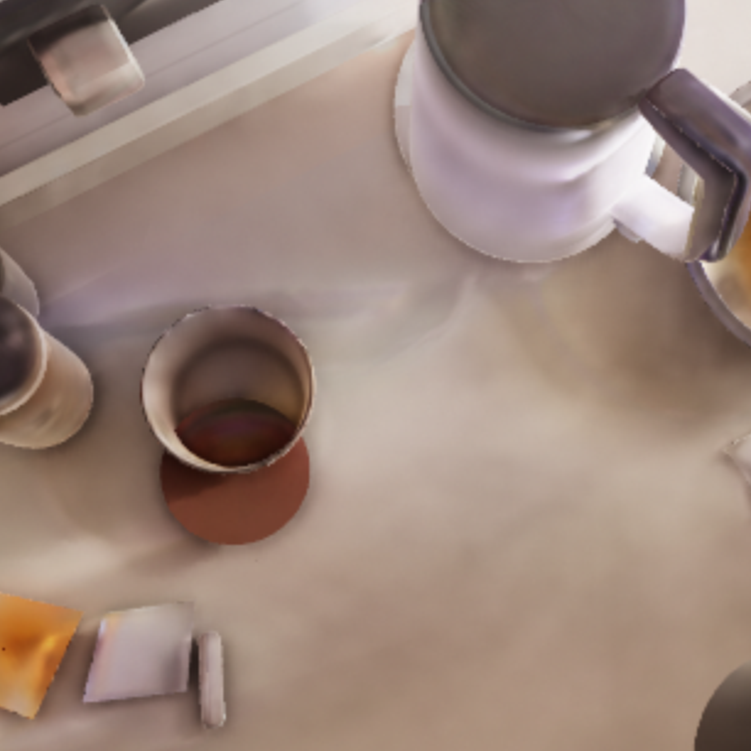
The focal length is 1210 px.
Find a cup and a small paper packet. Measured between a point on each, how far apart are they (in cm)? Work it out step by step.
Cup: at (229, 415), depth ≈ 79.0 cm
Small paper packet: at (155, 663), depth ≈ 76.6 cm
Gap in the image plane ≈ 16.2 cm
Depth gap = 79.0 - 76.6 = 2.4 cm
Distance = √(gap in the image plane² + depth gap²) = √(16.2² + 2.4²) = 16.4 cm
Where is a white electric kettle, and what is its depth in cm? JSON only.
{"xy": [519, 87], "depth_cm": 59.1}
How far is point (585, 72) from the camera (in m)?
0.594
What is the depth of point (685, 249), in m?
0.696
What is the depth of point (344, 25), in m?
0.806
